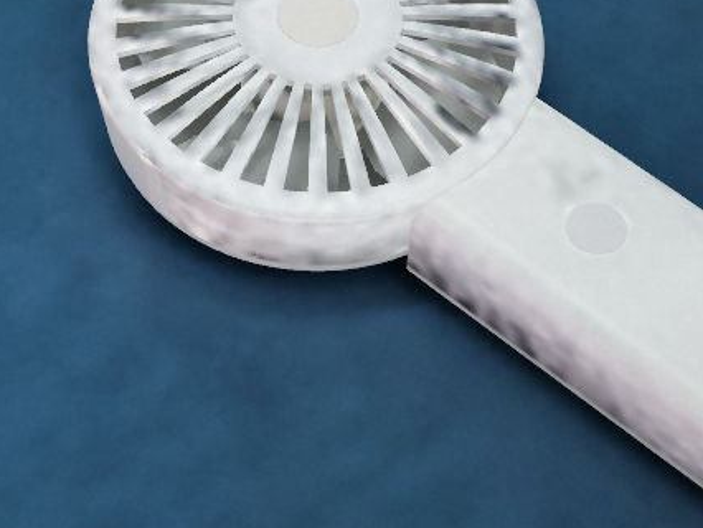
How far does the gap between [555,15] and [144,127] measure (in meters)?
0.11

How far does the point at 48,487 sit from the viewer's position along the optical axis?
339 mm

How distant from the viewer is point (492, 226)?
34.2cm

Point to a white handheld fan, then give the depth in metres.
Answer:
[301,119], 0.366 metres

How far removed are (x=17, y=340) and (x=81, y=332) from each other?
0.51 inches

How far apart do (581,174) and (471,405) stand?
51mm

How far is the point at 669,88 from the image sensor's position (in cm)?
39.6

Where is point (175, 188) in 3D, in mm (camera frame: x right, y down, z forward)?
(-34, -15, 347)

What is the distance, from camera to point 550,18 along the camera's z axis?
405mm

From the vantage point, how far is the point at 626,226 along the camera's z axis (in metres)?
0.34

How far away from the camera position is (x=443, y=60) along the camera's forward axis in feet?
1.18

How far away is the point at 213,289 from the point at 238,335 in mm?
12

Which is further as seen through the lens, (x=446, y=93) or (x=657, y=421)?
(x=446, y=93)

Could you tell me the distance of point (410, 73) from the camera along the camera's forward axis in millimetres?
374

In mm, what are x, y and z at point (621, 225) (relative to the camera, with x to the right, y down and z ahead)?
(52, -8, 343)

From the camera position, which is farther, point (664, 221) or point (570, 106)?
point (570, 106)

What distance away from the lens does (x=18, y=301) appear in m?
0.36

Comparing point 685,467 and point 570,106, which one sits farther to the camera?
point 570,106
